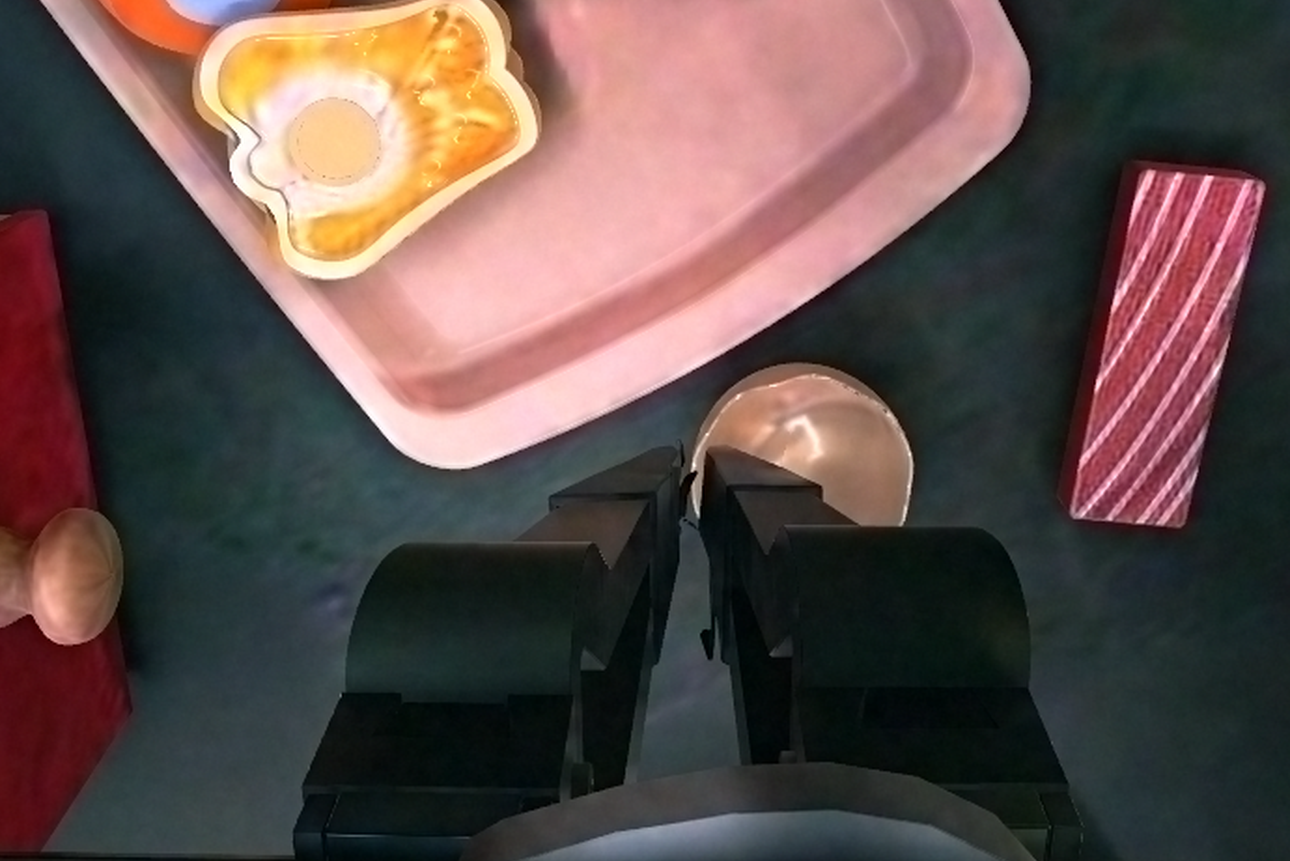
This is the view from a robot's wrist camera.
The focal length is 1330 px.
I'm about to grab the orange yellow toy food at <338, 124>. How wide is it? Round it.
6 cm

